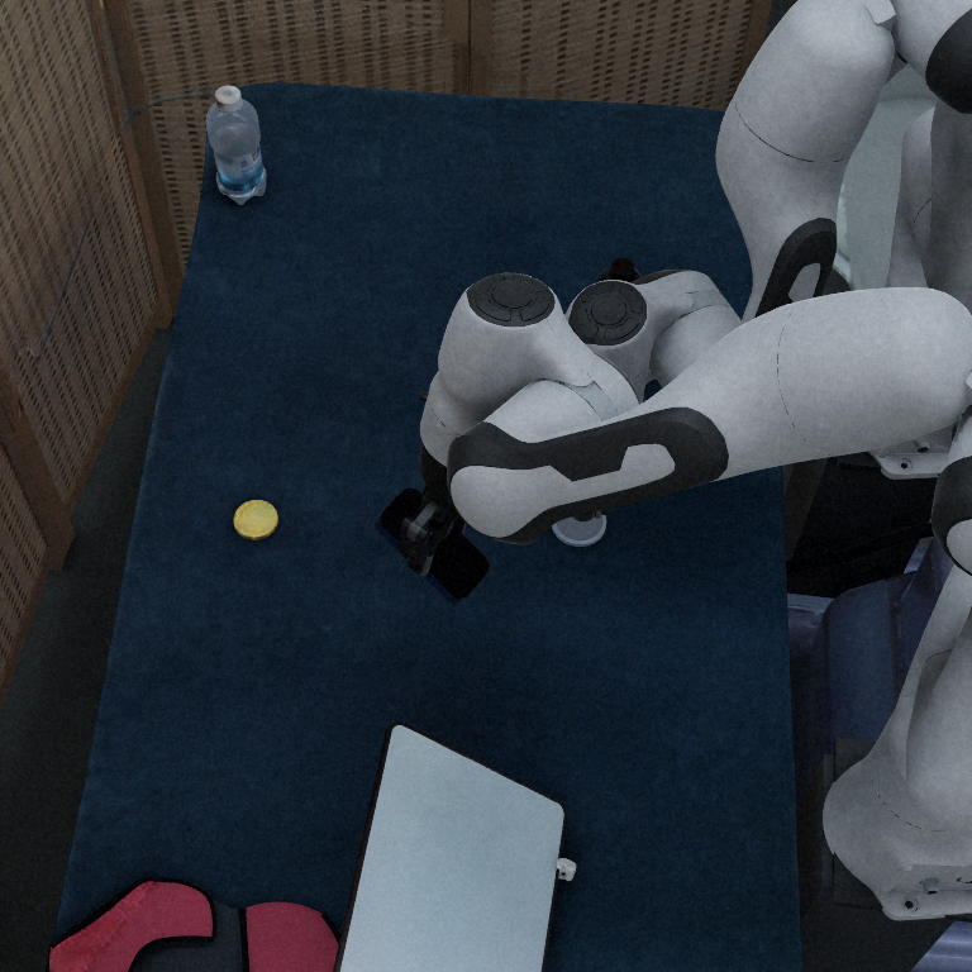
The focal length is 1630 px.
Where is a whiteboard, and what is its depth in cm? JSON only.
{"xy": [430, 887], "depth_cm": 144.5}
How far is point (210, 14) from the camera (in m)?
2.25
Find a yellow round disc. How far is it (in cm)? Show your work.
Location: (252, 524)
Edge pixels: (232, 520), (278, 520)
Size in pixels = 278 - 232 = 46 px
Physical size ≈ 4.9 cm
Depth = focal length · physical size / size in pixels = 1630 · 4.9 / 46 = 173.6 cm
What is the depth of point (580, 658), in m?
1.70
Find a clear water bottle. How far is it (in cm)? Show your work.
Location: (241, 158)
Edge pixels: (214, 155), (260, 149)
Size in pixels = √((260 - 214)² + (155 - 149)²) = 46 px
Physical size ≈ 5.6 cm
Depth = focal length · physical size / size in pixels = 1630 · 5.6 / 46 = 198.4 cm
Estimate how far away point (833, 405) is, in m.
1.06
